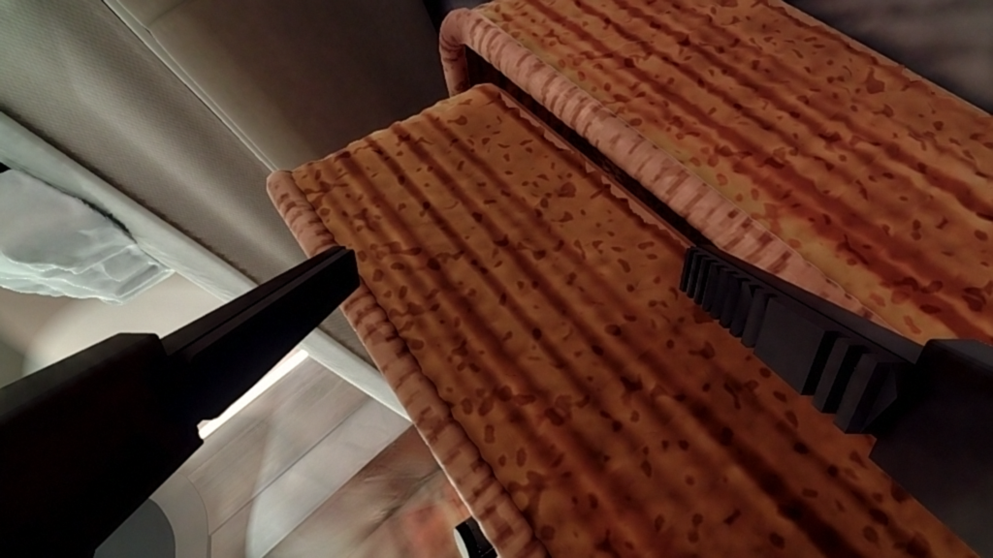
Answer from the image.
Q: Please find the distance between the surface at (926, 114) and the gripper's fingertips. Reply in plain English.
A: My estimate: 18.0 centimetres.
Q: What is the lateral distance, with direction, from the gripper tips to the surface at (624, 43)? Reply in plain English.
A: Maybe 4.7 centimetres right.
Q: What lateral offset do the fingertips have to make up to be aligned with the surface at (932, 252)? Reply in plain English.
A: For the surface at (932, 252): 14.0 centimetres right.
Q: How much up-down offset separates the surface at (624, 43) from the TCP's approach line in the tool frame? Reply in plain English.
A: Jog 7.5 centimetres up.
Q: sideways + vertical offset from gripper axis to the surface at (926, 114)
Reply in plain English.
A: Move the gripper 16.2 centimetres right and 4.3 centimetres up.
